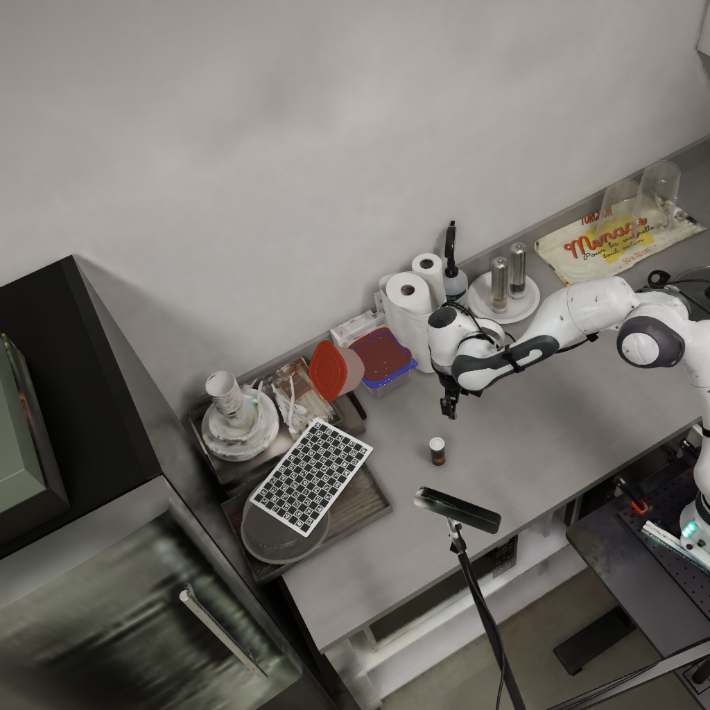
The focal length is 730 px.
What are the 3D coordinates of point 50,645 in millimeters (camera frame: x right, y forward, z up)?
(-524, 1257, -501)

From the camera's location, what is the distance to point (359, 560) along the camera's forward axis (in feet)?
6.229

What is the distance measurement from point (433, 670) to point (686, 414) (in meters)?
1.274

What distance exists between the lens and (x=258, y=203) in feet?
5.891

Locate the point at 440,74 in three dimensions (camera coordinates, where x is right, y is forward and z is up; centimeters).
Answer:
(21.1, 179.6, 69.1)

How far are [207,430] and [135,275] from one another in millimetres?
551

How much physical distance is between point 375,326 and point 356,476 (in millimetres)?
473

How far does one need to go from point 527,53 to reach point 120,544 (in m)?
1.537

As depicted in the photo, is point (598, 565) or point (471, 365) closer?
point (471, 365)

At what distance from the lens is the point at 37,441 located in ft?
4.042

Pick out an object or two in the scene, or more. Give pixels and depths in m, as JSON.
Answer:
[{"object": "red lid", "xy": [390, 356], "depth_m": 2.171}, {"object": "checkered marker board", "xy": [300, 477], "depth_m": 1.953}]

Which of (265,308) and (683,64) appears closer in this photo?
(265,308)

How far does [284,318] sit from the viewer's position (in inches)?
83.52

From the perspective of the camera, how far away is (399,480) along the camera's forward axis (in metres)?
2.020

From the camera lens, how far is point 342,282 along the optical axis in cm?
213.6

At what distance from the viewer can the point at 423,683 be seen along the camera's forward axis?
2550mm

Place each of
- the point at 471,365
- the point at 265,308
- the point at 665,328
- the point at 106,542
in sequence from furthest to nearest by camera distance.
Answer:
the point at 265,308, the point at 471,365, the point at 665,328, the point at 106,542

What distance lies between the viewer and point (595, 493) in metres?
2.162
